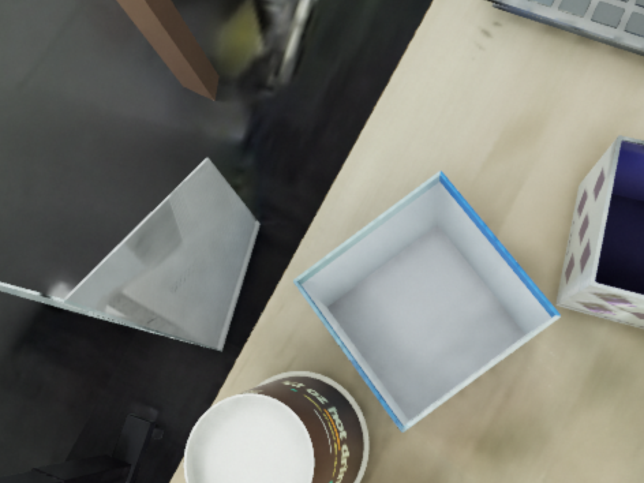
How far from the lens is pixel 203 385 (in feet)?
4.222

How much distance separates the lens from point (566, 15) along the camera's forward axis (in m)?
0.394

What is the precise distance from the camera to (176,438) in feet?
4.161

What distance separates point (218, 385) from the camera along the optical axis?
4.204 ft

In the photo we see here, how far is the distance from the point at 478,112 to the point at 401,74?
5.8 cm

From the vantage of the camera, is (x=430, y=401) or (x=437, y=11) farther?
(x=437, y=11)

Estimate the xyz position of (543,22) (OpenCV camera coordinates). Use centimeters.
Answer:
(14.5, -14.1, 41.6)

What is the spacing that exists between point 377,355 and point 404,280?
0.050m

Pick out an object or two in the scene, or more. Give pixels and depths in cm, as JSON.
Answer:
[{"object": "brown paper cup", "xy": [269, 482], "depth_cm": 27.8}, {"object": "open box", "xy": [625, 240], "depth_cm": 37.2}, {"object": "grey angular panel", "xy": [148, 284], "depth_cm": 97.7}]

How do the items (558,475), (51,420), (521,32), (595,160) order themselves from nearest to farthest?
(558,475) < (595,160) < (521,32) < (51,420)

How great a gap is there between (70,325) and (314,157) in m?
0.652

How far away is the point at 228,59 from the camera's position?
4.810ft

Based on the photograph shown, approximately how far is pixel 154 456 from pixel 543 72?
3.723 ft

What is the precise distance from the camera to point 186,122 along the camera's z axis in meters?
1.445

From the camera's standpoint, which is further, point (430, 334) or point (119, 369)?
point (119, 369)

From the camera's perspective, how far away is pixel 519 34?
1.373 ft

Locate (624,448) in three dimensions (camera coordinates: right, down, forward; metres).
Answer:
(0.174, 0.119, 0.345)

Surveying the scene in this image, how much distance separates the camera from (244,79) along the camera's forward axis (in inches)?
56.94
